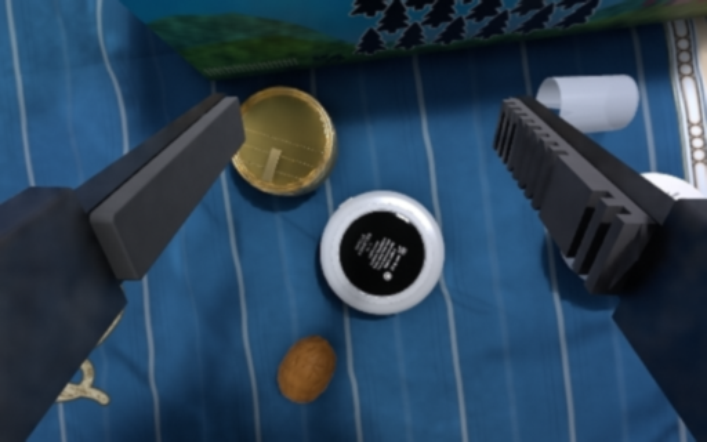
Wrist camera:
Is the hollow cylinder at column 598, row 95 more in the foreground than the spot at pixel column 533, row 391?
yes

Could you figure out which of the spot at pixel column 0, row 15 and the brown walnut at column 314, row 372 is farther away?
The spot at pixel column 0, row 15 is the more distant one.

What distance is the spot at pixel column 354, row 423 from the camera at? I need it in mm.
It's 251 mm away.

Let me check the distance from the brown walnut at column 314, row 372 to the hollow cylinder at column 598, row 95. I need it in mm.
About 226 mm.

how far away is the spot at pixel column 149, row 358 from the camera in this shot
I need it in mm.
Somewhere near 260 mm.

How far off is the spot at pixel column 539, row 44 from whoever took this picture? I need it in mm.
241 mm, roughly.

Checking: how far is the spot at pixel column 293, row 424 from my camera right now? I need it in mm.
Around 254 mm.

Depth estimate for the spot at pixel column 50, row 171, please. I need it in mm.
Estimated at 262 mm.

